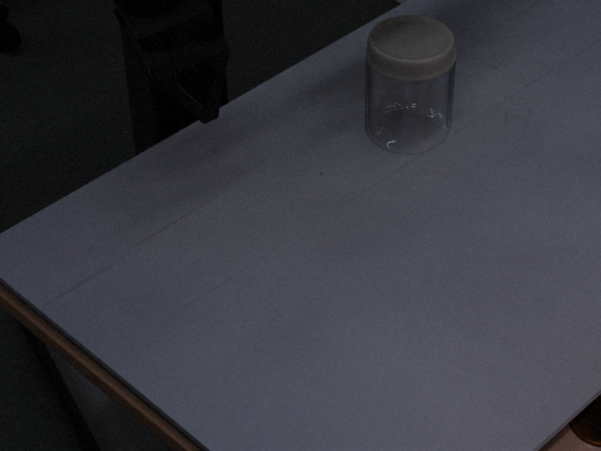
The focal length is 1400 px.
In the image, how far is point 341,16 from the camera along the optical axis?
2.736m

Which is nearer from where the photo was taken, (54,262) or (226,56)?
(226,56)

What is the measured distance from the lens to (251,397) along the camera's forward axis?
3.630 ft

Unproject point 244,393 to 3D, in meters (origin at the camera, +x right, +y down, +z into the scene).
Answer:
(-0.044, 0.133, 1.110)

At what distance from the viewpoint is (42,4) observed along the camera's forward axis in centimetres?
278.4

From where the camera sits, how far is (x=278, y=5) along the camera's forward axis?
2768mm

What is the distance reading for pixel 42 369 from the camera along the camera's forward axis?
192.7 centimetres

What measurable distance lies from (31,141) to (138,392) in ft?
4.596

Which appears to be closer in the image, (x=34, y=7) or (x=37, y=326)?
(x=37, y=326)

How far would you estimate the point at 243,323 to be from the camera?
1.169 metres

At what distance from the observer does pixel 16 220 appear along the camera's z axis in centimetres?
228.9

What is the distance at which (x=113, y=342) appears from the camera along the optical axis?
45.47 inches

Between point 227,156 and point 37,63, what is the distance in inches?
54.15

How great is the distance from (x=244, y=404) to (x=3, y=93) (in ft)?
5.200

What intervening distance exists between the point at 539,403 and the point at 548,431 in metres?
0.030

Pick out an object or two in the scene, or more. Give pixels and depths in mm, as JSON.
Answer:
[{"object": "clear jar", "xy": [426, 111], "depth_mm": 1299}, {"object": "cream white jar lid", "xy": [399, 56], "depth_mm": 1274}]

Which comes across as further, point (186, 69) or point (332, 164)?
point (332, 164)

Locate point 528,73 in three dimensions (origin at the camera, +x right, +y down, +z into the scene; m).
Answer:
(0.235, -0.156, 1.436)
